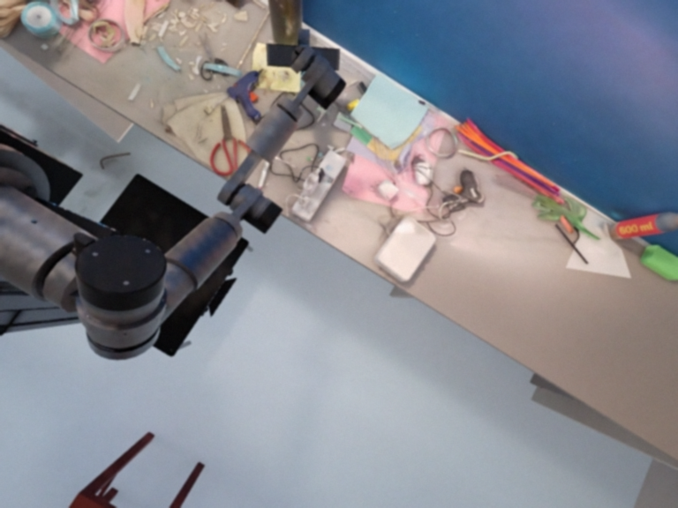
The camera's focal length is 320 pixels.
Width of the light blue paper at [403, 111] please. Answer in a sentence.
I'd estimate 17.3 cm.

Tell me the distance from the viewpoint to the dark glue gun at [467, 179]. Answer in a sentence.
I'd say 90.6 cm.

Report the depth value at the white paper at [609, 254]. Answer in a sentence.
I'd estimate 94.6 cm.

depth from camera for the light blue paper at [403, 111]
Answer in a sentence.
The camera is 92.2 cm from the light blue paper at [403, 111].

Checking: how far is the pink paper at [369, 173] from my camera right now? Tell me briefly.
90.2 cm from the camera.

